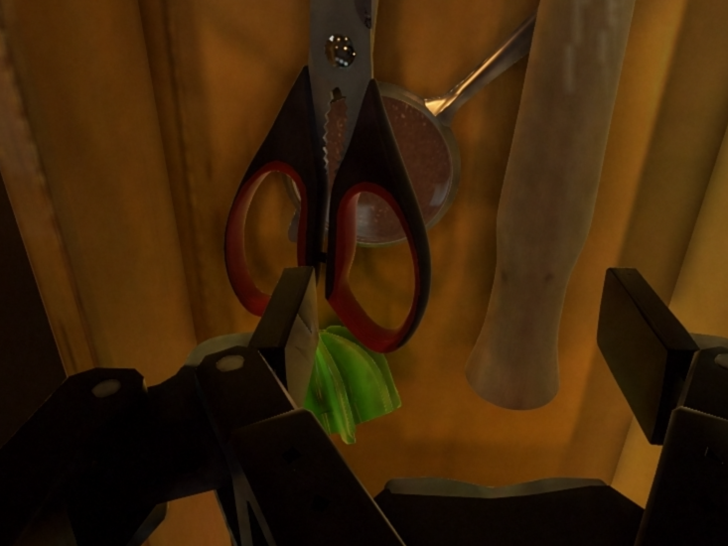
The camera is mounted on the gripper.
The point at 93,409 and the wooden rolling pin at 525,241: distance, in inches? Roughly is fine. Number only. 7
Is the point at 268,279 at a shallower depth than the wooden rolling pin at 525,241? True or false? False.
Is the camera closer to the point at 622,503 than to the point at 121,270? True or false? True.
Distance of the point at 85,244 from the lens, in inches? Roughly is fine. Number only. 8
